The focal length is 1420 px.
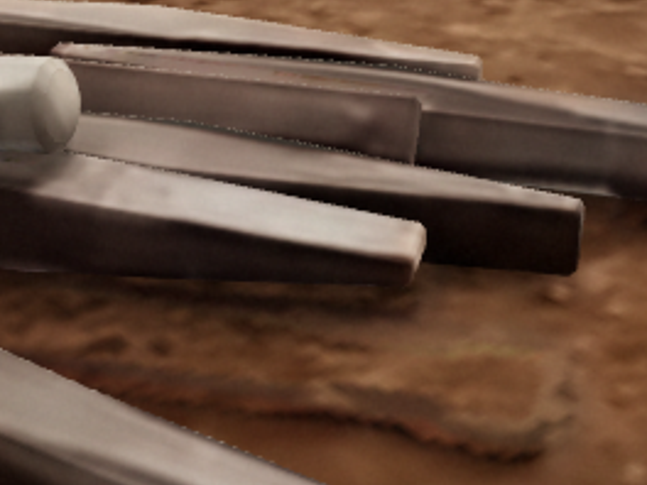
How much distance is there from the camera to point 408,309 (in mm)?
270

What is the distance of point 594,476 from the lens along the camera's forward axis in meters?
0.229

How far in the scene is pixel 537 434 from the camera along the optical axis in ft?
0.781

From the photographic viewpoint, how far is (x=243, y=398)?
24.9 cm

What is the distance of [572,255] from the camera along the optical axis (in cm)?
27.4

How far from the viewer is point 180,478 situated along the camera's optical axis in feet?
0.678

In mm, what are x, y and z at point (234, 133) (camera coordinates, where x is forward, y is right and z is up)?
(296, -19, 23)

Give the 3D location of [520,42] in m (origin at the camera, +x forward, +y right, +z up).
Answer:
(0.370, 0.051, 0.051)

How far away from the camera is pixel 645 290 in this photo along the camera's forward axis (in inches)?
10.74

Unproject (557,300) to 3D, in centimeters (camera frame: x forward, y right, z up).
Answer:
(27.1, 4.4, -1.1)

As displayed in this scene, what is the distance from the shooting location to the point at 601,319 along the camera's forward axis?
265 millimetres

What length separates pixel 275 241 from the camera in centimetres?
26.5
